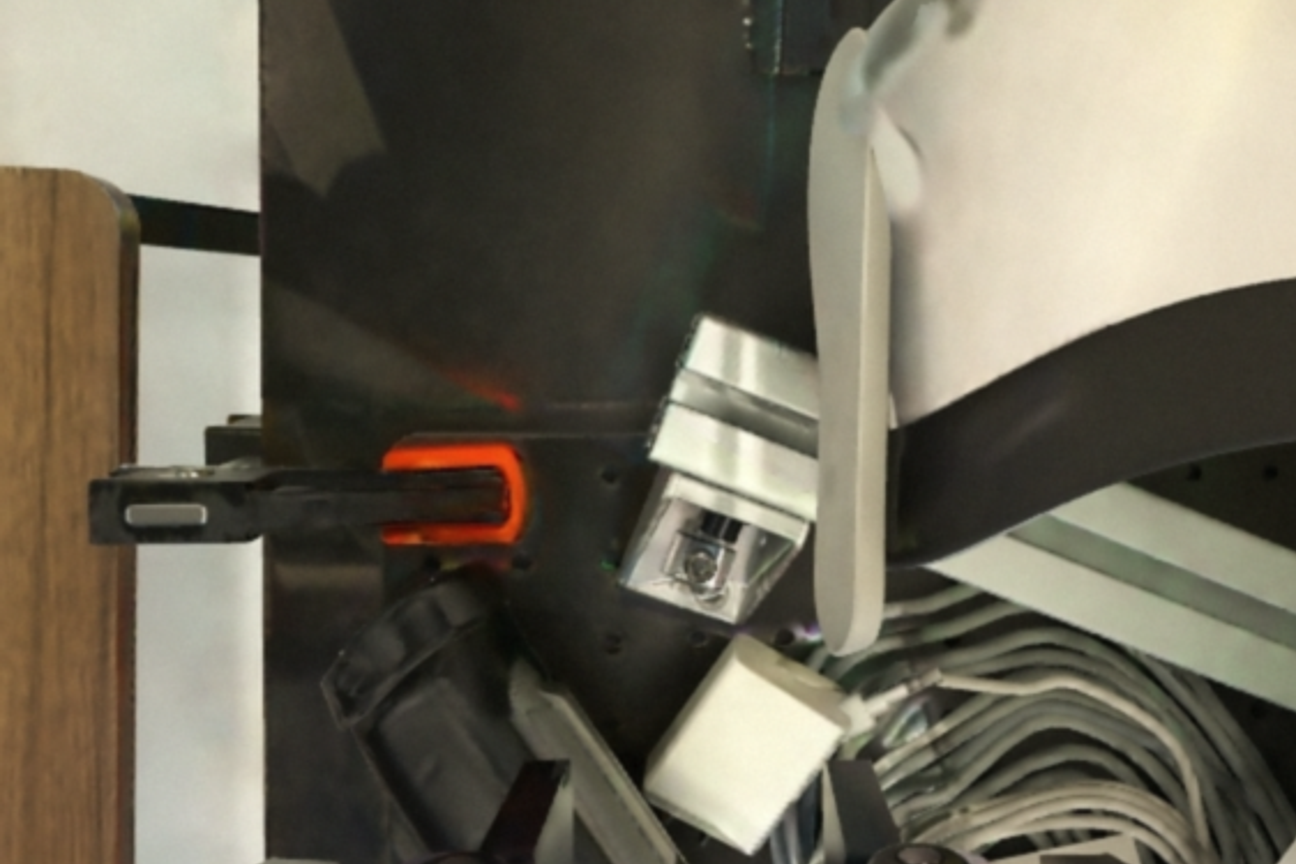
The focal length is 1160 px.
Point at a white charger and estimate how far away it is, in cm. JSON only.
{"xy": [773, 703], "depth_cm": 30.7}
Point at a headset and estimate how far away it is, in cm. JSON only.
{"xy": [1170, 118], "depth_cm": 18.0}
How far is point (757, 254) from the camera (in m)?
0.35
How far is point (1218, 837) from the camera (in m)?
0.35
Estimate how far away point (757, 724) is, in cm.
30.9
